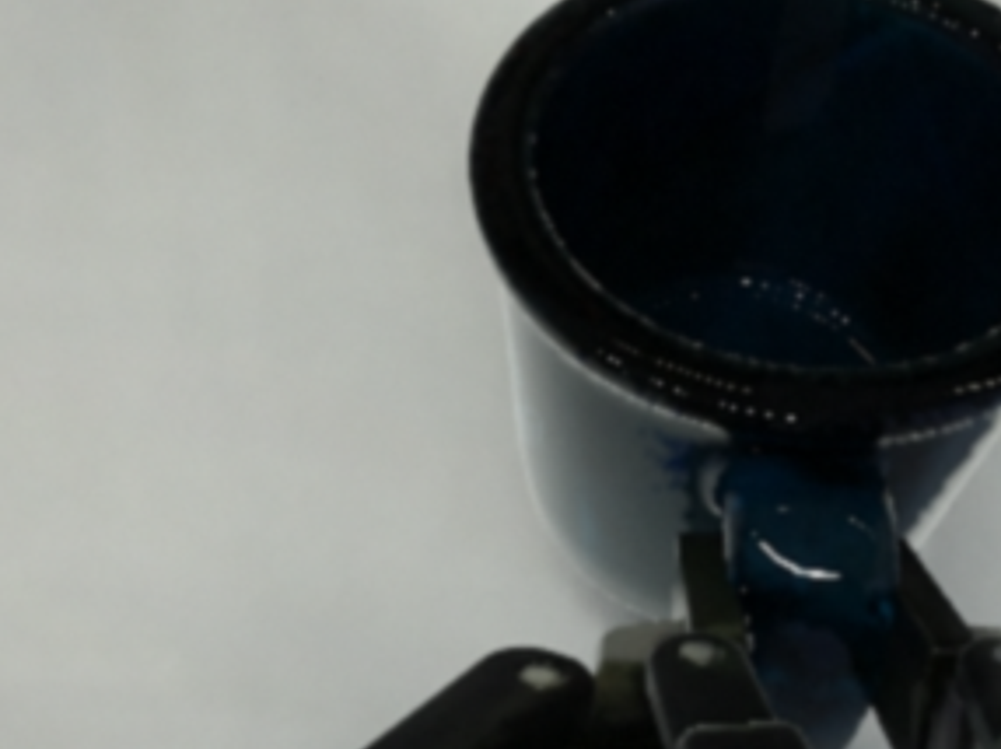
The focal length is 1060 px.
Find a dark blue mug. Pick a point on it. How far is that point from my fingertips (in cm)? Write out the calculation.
Where the fingertips would meet: at (785, 594), depth ≈ 17.1 cm
Dark blue mug: at (789, 341), depth ≈ 24.6 cm
Ahead = object depth - fingertip depth = 24.6 - 17.1 = 7.5 cm
Right of the fingertips ≈ 1.2 cm
Down from the fingertips ≈ -5.4 cm
Total distance = √(ahead² + right² + down²) = √(7.5² + 1.2² + (-5.4)²) = 9.3 cm
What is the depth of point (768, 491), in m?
0.149
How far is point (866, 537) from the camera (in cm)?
14.6
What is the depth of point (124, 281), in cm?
26.9
